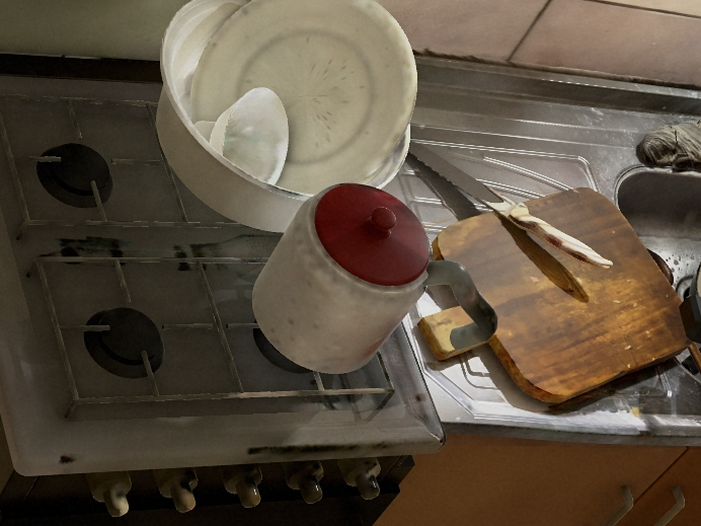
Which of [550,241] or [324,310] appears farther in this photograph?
[550,241]

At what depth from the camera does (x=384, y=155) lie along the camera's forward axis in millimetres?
2140

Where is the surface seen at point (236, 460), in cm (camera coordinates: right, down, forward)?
(-11.6, 20.1, 197.4)

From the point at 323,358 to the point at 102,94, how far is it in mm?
426

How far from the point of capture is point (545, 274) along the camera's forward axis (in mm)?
2324

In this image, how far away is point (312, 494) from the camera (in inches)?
79.23

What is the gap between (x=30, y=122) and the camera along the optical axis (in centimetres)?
213.1

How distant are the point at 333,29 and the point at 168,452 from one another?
548 mm

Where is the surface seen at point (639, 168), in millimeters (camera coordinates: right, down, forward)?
(382, -124, 2558)

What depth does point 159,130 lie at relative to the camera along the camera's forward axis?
212.8 centimetres

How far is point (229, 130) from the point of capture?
7.028 feet

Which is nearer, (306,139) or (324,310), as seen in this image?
(324,310)

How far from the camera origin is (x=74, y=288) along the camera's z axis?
2.013 m

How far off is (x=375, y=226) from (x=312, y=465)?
26.5cm

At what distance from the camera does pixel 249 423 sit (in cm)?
200.1

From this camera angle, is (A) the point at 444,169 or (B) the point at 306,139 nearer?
(B) the point at 306,139

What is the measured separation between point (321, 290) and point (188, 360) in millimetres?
174
